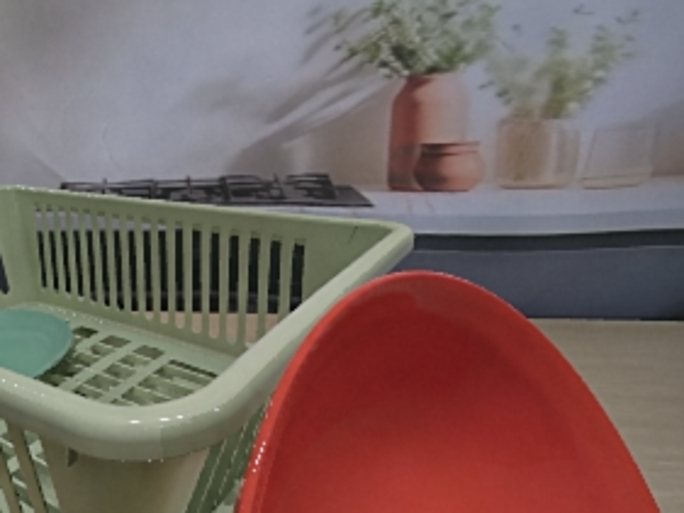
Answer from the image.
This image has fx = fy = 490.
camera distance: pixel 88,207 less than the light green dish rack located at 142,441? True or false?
false
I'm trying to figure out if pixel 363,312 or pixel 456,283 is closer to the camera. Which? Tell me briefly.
It looks like pixel 363,312 is nearer.
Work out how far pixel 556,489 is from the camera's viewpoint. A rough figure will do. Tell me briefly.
16 cm from the camera.
